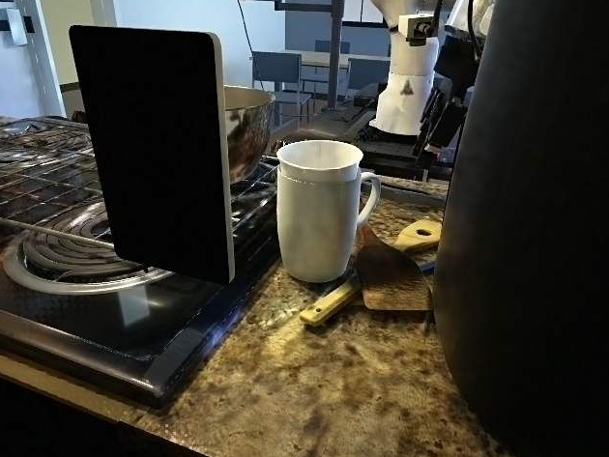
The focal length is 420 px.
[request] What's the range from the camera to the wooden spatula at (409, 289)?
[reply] 440 mm
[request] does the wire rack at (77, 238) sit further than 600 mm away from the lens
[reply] nope
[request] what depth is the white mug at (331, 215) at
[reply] 424 mm
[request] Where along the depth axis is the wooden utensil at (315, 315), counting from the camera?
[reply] 403 mm
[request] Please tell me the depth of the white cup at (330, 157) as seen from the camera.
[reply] 480 mm
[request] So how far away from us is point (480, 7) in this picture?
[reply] 503 mm
